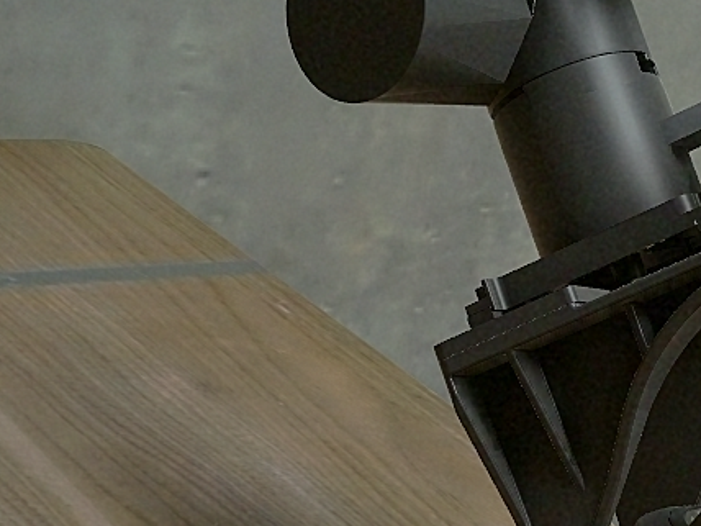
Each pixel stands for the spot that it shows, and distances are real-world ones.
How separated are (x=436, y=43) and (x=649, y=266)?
113 mm

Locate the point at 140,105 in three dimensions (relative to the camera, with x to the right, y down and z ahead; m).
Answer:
(-0.133, -0.100, 1.277)

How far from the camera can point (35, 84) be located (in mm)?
1233

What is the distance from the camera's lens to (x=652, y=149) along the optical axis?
0.61 meters

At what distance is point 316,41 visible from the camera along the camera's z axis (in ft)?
1.95

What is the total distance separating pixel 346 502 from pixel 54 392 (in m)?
0.15

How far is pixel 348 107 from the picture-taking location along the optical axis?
1363mm

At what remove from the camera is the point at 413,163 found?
1.41m

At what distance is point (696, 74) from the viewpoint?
5.011 ft

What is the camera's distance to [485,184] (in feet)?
4.77

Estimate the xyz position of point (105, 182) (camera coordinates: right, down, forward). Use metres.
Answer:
(-0.144, -0.047, 1.188)

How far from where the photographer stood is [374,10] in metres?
0.58

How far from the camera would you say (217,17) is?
1.28 m

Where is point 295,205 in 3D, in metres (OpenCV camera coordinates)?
(-0.038, -0.039, 1.369)

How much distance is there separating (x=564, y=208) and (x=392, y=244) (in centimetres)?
81.5
